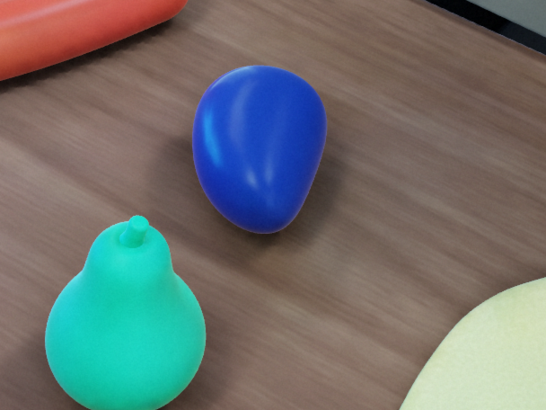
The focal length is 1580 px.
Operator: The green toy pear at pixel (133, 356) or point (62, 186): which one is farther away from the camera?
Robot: Point (62, 186)
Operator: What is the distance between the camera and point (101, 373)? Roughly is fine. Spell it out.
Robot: Forty centimetres
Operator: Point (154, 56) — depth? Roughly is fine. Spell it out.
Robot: Fifty-two centimetres
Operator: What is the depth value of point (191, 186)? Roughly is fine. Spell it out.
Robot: Forty-eight centimetres
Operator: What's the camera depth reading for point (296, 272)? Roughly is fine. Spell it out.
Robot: Forty-six centimetres
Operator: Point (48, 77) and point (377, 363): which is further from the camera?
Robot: Point (48, 77)
